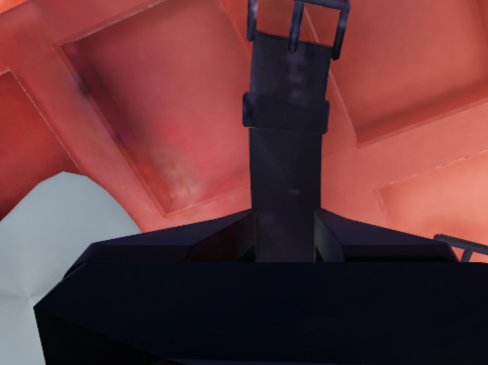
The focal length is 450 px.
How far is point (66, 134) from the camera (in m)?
0.15
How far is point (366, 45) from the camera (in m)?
0.15
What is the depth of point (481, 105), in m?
0.14
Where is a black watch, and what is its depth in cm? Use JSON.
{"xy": [296, 88], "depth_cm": 12.9}
